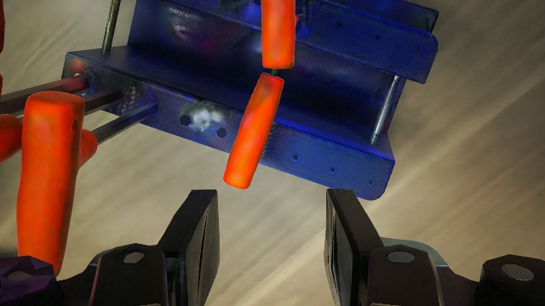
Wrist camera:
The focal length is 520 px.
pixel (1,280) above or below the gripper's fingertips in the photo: Below
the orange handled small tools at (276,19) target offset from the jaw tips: Right: 0 cm / up: 5 cm / forward: 9 cm
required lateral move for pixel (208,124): Left
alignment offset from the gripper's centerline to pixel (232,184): Left: 2 cm / down: 3 cm
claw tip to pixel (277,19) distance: 10 cm
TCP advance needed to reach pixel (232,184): 11 cm
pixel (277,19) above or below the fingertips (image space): Above
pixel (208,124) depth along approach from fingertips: 15 cm
